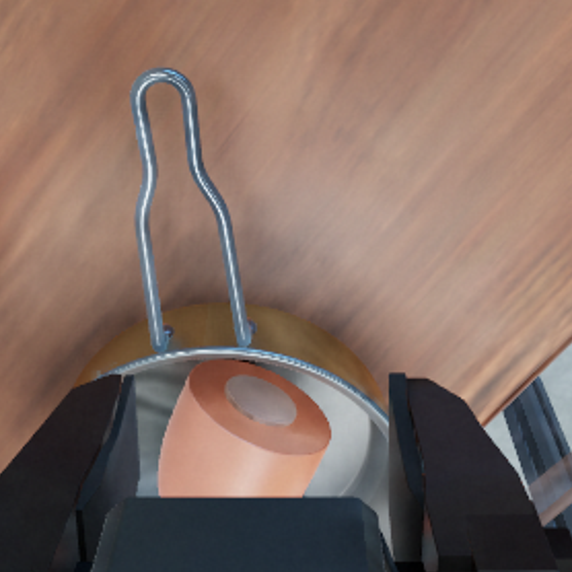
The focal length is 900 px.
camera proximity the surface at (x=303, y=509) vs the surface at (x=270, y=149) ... the surface at (x=303, y=509)
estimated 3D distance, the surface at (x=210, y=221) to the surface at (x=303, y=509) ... 13 cm
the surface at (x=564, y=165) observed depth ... 22 cm
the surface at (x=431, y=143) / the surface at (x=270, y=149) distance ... 4 cm
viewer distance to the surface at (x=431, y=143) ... 21 cm
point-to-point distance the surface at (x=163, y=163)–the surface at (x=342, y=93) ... 5 cm
